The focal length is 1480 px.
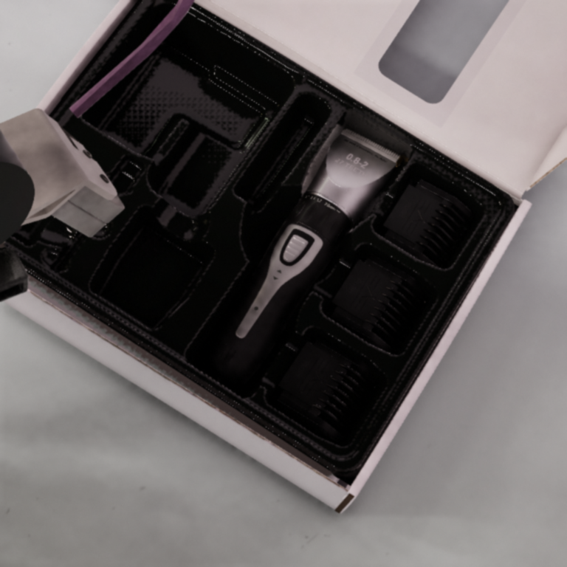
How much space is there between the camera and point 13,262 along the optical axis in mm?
701

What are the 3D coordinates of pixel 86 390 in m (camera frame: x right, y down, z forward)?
(-0.116, 0.063, 0.873)

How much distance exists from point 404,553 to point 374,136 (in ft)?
0.82

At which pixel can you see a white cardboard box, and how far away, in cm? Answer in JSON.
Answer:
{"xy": [486, 87], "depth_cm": 89.5}

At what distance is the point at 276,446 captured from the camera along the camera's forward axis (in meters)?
0.81

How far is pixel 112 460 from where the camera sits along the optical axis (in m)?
0.86

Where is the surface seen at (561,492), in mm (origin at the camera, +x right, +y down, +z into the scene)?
(166, 125, 885)

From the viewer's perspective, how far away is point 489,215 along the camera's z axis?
87.7 centimetres

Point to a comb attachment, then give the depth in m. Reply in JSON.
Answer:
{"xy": [316, 382], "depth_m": 0.839}

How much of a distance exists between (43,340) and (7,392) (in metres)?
0.04

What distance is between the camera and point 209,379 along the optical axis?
823 mm

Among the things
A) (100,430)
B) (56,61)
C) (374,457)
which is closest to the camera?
(374,457)

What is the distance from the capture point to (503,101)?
35.15 inches

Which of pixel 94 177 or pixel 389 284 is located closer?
pixel 94 177

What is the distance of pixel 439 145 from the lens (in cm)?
88.2

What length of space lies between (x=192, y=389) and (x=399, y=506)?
14.2 centimetres

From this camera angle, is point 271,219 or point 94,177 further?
point 271,219

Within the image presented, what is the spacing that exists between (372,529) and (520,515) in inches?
3.54

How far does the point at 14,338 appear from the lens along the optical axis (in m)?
0.88
